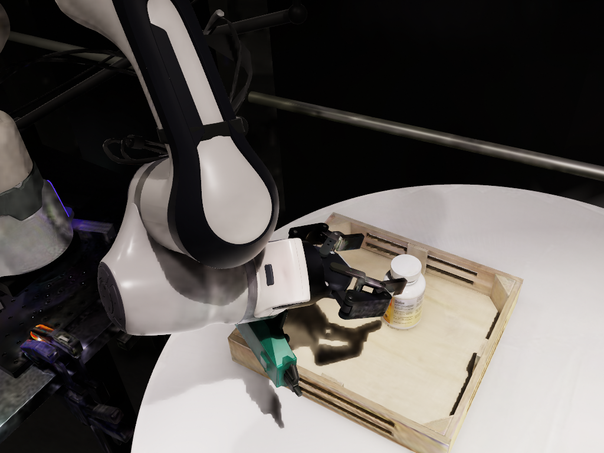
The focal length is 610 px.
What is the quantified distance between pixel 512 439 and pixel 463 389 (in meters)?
0.08

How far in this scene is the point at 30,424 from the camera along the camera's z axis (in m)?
1.96

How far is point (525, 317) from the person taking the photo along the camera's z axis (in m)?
0.85

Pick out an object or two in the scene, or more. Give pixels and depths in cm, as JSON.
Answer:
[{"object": "white bottle lid", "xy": [407, 263], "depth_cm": 79.1}]

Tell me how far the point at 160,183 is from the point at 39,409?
1762 millimetres

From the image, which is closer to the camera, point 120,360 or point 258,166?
point 258,166

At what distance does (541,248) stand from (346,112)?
746 millimetres

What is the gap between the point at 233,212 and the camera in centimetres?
49.4

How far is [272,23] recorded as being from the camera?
105.8cm

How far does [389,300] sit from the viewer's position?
0.68m

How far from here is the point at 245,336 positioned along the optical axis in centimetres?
72.2

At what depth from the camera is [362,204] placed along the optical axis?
104.2 cm

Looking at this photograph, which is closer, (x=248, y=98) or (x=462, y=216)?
(x=462, y=216)

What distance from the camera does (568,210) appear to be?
1008 millimetres

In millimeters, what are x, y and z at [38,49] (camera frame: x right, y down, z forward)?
(-953, -639, 2197)

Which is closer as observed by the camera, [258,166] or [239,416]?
[258,166]

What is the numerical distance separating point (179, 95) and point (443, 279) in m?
0.55

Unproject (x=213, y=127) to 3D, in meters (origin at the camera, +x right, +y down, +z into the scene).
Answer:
(-0.072, -0.081, 0.495)
